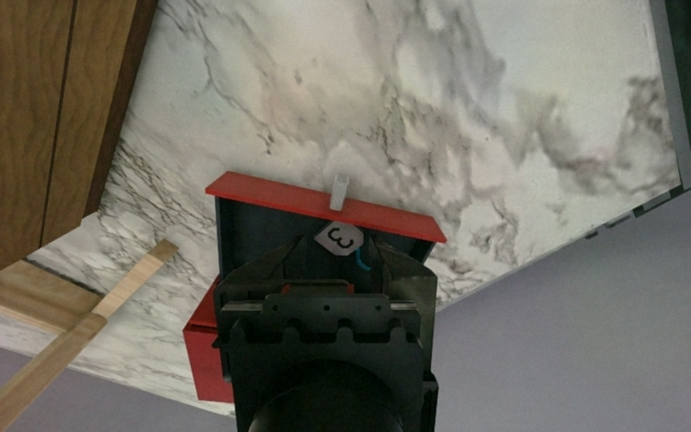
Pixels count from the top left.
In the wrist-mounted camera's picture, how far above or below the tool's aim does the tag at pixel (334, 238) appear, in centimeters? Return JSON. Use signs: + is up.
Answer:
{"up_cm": 0.9}
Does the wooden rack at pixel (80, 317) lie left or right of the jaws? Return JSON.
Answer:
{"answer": "left"}
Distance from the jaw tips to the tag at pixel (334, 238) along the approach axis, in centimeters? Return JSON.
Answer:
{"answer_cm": 0.7}
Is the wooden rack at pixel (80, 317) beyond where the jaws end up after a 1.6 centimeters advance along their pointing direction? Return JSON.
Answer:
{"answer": true}
